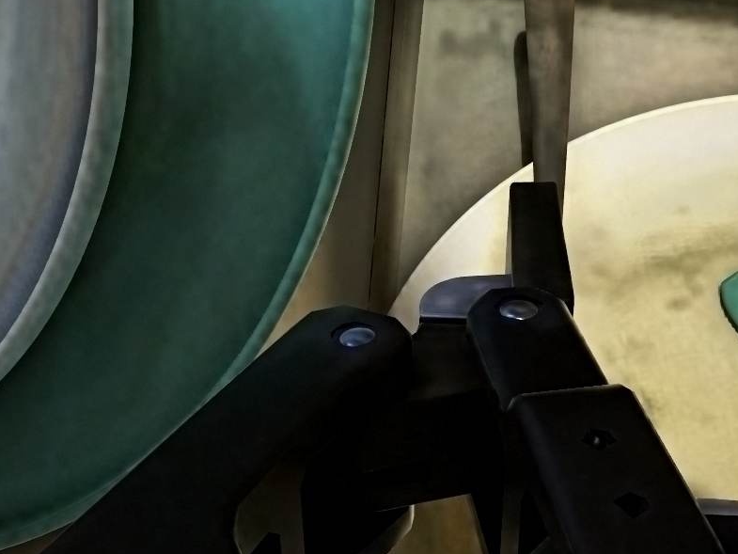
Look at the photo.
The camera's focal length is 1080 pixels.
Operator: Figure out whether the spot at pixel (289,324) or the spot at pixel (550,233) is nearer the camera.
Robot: spot at pixel (550,233)
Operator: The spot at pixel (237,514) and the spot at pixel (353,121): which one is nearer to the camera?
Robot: spot at pixel (237,514)
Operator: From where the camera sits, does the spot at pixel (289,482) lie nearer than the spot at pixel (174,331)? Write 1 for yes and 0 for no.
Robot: 1
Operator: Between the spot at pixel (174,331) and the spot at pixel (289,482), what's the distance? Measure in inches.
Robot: 4
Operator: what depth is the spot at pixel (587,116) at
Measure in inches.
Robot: 13
